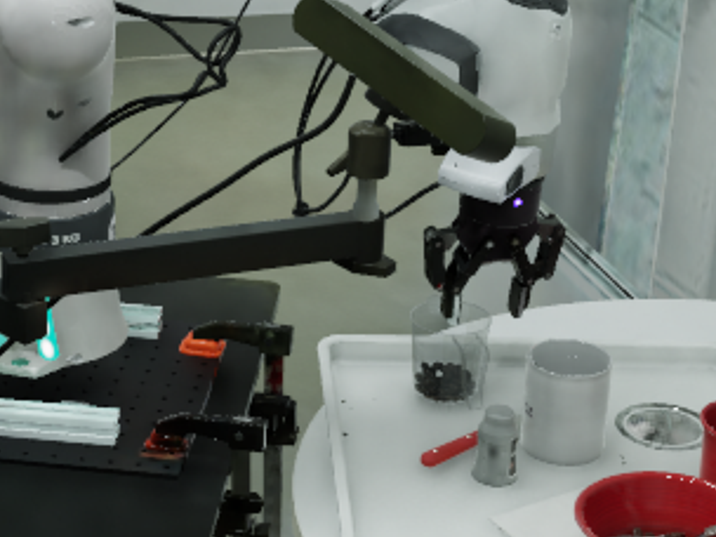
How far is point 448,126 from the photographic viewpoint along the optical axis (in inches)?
47.39

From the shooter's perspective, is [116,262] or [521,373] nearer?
[116,262]

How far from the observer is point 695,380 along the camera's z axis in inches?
84.70

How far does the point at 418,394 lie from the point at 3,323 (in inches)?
36.40

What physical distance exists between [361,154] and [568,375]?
0.723 meters

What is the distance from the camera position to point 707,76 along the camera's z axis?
9.567 feet

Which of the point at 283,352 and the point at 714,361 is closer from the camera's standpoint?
the point at 283,352

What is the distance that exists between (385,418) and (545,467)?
6.85 inches

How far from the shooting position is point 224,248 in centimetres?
124.3

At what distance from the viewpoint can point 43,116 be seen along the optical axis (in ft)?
5.788

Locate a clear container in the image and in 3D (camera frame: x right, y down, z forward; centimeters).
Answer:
(462,359), at (10.2, 8.8, 199.7)

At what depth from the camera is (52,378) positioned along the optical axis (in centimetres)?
193.6

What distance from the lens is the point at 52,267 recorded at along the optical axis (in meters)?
1.197

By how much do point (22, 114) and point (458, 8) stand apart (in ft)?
1.289

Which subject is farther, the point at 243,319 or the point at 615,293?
the point at 615,293

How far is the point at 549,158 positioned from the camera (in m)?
1.870

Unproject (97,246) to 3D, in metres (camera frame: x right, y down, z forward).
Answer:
(-0.155, -0.013, 1.215)

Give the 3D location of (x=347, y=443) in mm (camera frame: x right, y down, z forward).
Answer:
(-10, 170, 1985)
